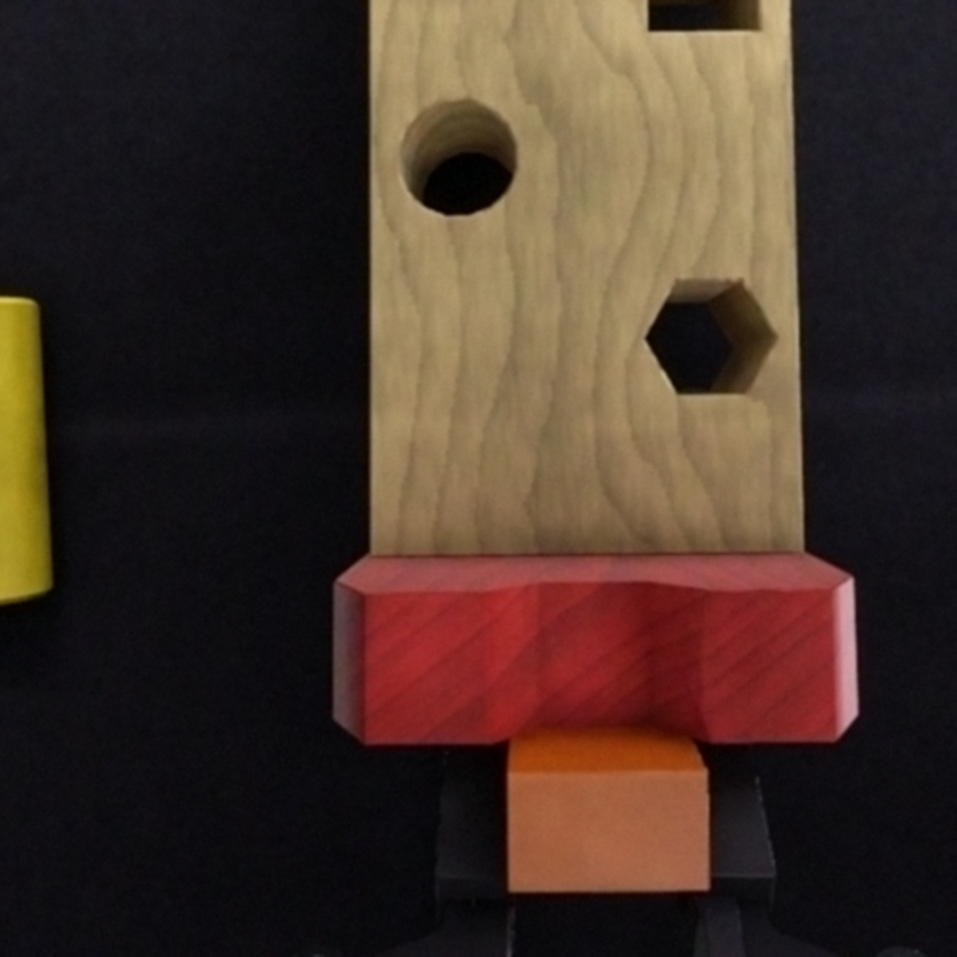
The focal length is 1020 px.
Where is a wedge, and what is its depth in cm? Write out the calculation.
Location: (555, 819)
Opposite edges: (506, 810), (708, 808)
Apparent size = sqrt((708 - 506)^2 + (810 - 808)^2) = 202 px
Actual size ≈ 2.0 cm
Depth = focal length * actual size / apparent size = 1020 * 2.0 / 202 = 10.1 cm
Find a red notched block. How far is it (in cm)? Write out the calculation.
Location: (467, 622)
Opposite edges: (333, 649), (855, 647)
Apparent size = sqrt((855 - 333)^2 + (649 - 647)^2) = 522 px
Actual size ≈ 5.7 cm
Depth = focal length * actual size / apparent size = 1020 * 5.7 / 522 = 11.1 cm
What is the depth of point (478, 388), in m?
0.137
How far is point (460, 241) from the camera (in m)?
0.138
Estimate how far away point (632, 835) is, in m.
0.100
